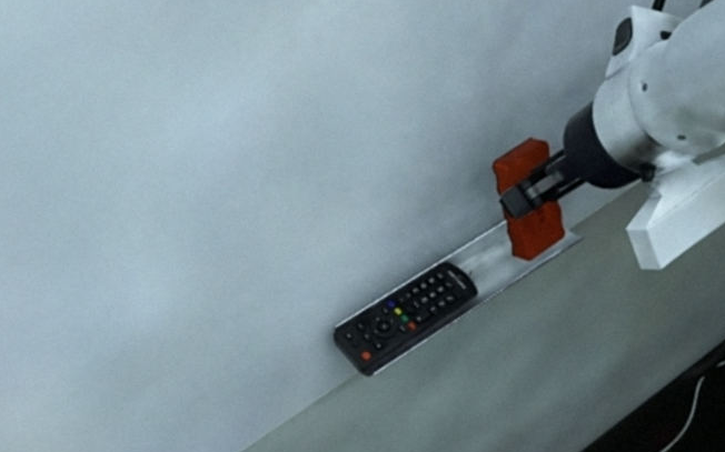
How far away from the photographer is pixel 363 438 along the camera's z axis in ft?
3.72

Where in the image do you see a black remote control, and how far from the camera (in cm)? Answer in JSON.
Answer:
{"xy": [390, 314], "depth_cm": 90.5}

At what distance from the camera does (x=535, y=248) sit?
887 mm

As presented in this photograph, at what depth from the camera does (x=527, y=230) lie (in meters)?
0.87

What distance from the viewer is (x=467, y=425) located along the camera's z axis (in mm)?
1323

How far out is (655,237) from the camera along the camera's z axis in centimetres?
68.6

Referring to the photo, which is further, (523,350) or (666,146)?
(523,350)

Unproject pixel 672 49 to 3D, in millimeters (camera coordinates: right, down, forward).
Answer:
(205, -117, 618)

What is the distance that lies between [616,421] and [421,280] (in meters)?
1.00

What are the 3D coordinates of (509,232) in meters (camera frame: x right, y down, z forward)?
(0.144, 0.008, 0.885)

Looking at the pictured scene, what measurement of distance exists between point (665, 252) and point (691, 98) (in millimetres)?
134

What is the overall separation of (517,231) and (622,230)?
450mm

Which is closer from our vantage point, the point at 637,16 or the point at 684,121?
the point at 684,121

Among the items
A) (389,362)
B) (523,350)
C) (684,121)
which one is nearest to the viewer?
(684,121)

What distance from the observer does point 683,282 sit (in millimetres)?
1552

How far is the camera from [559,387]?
147.0 cm

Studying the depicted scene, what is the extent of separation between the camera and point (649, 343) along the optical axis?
5.338ft

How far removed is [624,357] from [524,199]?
3.003 feet
